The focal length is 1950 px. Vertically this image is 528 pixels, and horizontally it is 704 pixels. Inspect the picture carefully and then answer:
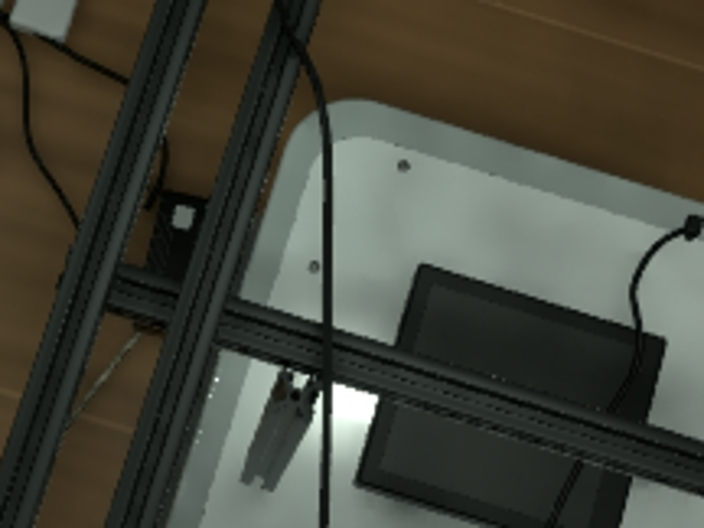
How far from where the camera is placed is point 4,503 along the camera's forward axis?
3.853ft

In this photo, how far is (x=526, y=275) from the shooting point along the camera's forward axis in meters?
1.664

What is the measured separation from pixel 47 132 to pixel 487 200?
0.675m

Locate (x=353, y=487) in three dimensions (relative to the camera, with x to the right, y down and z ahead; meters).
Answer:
(0.001, 0.184, 1.602)

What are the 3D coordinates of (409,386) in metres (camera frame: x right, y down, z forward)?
(0.036, 0.078, 1.244)

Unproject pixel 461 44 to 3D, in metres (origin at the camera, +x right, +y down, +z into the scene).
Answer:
(0.125, -0.252, 2.246)

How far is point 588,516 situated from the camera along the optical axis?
158.4 centimetres

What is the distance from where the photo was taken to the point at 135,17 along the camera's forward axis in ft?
7.250

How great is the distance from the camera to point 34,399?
1.185m

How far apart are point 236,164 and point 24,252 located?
0.938 metres

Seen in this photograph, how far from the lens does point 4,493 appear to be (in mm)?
1168

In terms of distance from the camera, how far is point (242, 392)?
1611mm

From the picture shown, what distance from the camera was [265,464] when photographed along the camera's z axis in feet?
4.974

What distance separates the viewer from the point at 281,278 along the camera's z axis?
1.639 meters
